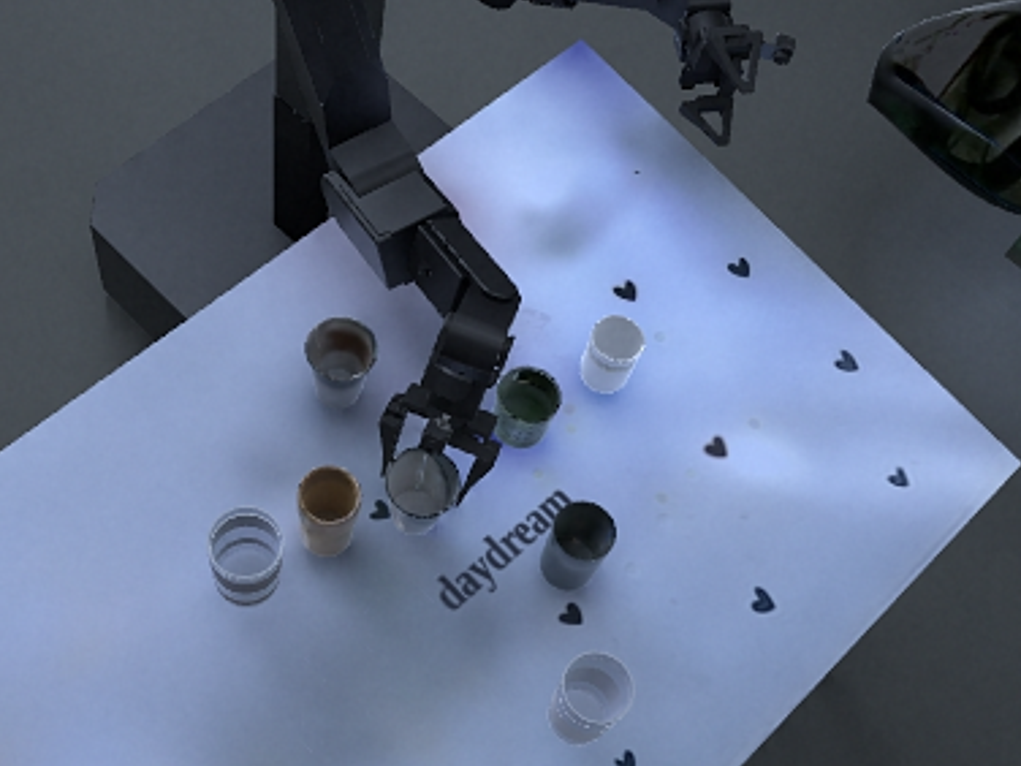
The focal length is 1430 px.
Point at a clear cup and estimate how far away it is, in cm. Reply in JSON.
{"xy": [251, 571], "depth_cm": 159.4}
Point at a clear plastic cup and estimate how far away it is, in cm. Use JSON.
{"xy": [604, 694], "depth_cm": 153.2}
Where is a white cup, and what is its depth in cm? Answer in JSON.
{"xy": [615, 340], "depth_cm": 173.3}
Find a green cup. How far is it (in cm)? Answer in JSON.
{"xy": [533, 395], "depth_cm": 171.7}
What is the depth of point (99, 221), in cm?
240.4
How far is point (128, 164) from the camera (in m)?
2.464
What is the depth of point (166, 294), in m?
2.346
